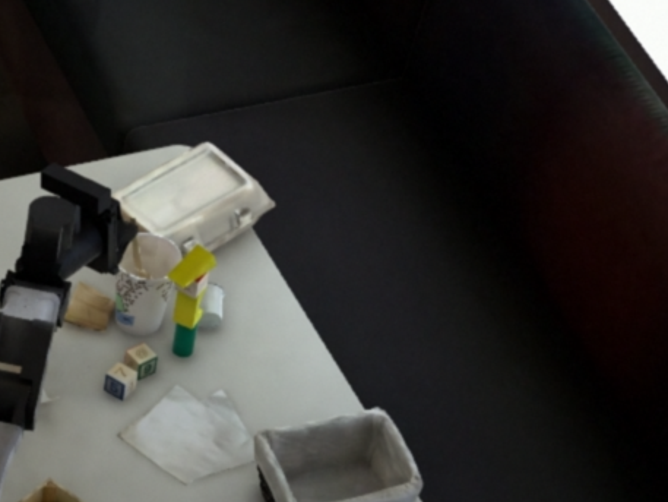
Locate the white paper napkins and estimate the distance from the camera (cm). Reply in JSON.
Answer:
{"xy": [212, 447], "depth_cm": 427.4}

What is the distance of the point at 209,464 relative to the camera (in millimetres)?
4252

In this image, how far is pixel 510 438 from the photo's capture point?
472.9 centimetres

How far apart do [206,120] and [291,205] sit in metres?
0.214

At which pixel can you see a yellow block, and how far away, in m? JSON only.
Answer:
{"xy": [186, 315], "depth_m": 4.327}

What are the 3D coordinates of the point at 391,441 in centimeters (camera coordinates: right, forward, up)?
(7.1, 422.6, -23.8)

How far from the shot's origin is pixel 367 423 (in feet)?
13.930

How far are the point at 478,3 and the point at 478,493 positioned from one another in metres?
0.798

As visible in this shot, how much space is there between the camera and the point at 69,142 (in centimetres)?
555.9

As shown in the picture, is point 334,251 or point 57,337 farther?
point 334,251

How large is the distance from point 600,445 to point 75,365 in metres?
0.820

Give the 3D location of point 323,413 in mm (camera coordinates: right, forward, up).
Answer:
(-13, 4350, -209)

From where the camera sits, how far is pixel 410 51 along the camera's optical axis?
5.248m

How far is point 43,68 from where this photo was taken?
5614 millimetres

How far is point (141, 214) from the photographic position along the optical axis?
4.458 metres

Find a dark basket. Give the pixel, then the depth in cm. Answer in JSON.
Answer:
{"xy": [319, 479], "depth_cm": 425.3}

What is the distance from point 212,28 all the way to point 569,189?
2.402ft

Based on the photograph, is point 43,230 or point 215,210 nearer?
point 43,230

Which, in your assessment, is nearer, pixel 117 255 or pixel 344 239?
pixel 117 255

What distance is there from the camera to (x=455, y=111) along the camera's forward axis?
16.779 feet
